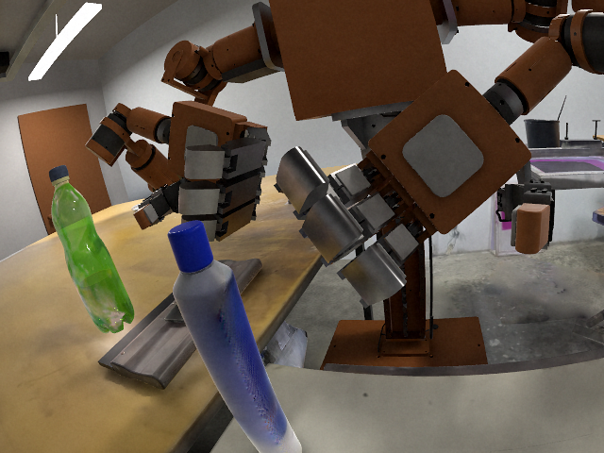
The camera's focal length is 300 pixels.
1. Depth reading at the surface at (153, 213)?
36.9 cm.
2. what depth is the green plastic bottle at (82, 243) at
34.0 cm.
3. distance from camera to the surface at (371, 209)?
26.6 cm.
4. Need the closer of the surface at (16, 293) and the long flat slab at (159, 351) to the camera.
The long flat slab at (159, 351).
